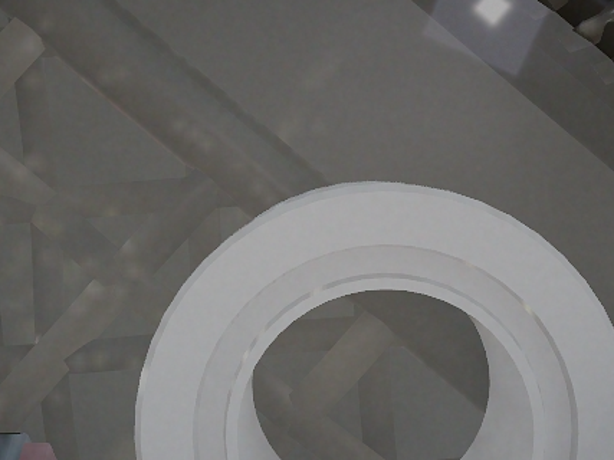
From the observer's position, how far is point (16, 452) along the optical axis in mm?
101

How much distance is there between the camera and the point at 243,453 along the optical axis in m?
0.118

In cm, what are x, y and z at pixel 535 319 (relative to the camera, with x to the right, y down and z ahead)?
(3.1, 1.2, 11.2)

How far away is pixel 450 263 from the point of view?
0.368 ft

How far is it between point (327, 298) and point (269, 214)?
0.53 inches

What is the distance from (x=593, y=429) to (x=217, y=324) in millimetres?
52

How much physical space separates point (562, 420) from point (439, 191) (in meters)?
0.036

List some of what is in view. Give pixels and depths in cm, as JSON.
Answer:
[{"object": "white tape roll", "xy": [495, 259], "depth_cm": 11.1}]

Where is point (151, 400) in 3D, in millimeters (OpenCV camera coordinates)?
(-21, 23, 112)

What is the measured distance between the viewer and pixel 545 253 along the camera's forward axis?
111 millimetres

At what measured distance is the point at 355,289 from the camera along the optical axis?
11.1cm

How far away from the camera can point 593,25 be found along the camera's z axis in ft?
0.440

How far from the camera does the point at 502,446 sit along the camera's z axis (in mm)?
127

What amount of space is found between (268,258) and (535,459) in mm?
45

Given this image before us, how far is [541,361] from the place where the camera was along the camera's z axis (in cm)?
11.3
